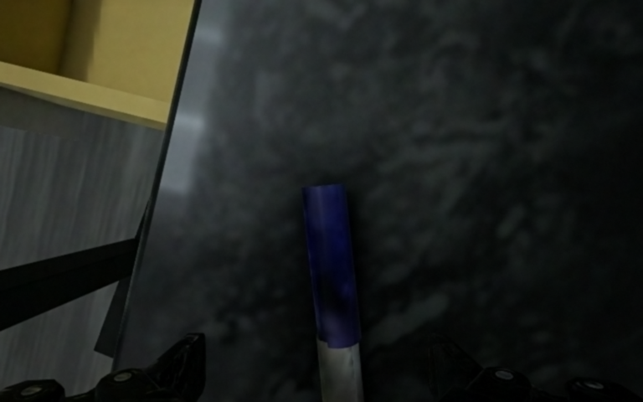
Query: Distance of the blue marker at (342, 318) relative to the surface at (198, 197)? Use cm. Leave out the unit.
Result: 7.9
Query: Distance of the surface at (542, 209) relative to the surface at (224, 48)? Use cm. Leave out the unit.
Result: 15.1
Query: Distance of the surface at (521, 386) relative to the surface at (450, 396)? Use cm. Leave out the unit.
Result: 2.6
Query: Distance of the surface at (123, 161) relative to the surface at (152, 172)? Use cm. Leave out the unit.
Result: 9.6
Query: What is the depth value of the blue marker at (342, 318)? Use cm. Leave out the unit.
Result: 12.9
